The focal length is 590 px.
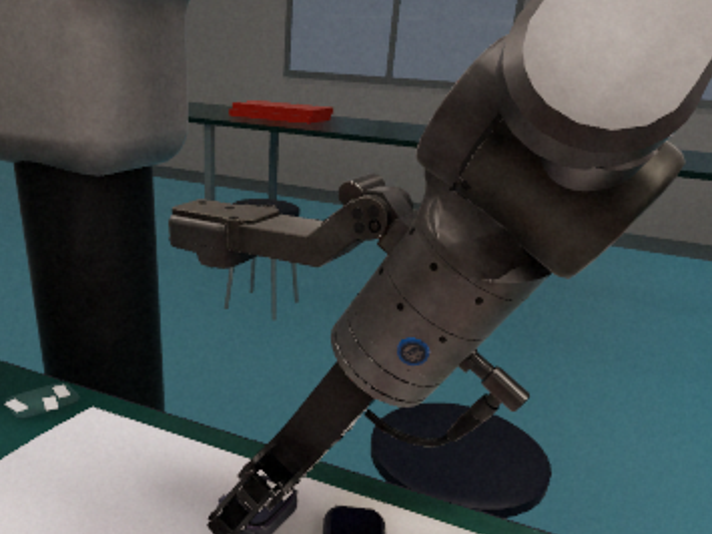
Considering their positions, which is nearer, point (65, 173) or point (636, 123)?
point (636, 123)

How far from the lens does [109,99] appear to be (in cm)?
48.6

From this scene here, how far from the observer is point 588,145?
0.603 ft

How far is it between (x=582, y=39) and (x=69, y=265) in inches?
19.62

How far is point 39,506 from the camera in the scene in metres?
0.371

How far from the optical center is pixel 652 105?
0.603ft

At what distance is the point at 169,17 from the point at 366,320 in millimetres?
404

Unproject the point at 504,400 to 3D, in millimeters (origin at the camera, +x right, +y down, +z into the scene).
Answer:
(64, 59, 262)

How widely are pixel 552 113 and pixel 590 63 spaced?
1.9 cm

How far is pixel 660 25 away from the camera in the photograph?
192 millimetres

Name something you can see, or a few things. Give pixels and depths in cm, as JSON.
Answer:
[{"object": "clear flat sheet", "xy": [51, 402], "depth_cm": 49.1}]

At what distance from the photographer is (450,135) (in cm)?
22.5

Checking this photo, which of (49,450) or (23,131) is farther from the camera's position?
(23,131)

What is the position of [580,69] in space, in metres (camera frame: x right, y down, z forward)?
(0.064, -0.056, 0.187)

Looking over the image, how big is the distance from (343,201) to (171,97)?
35.7 cm

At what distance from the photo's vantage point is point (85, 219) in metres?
0.539

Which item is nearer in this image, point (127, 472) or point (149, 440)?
point (127, 472)

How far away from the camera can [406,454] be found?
37.69 inches
